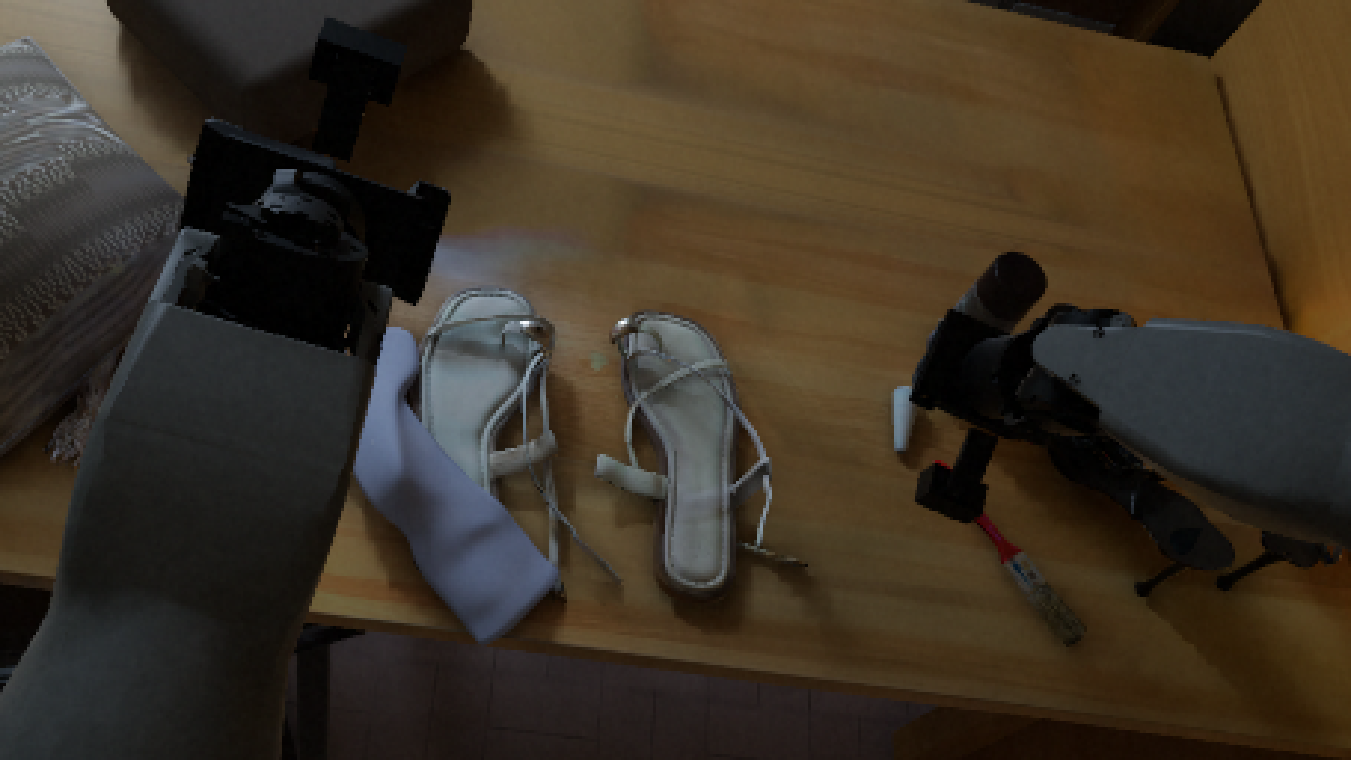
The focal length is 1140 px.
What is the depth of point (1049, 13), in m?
2.04
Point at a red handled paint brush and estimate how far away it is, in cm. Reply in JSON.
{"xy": [1040, 589], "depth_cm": 91.8}
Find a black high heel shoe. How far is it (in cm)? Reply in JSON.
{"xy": [1144, 500], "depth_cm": 92.5}
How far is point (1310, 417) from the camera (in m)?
0.56
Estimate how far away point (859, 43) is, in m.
1.20
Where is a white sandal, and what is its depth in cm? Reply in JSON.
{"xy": [651, 351], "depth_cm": 91.3}
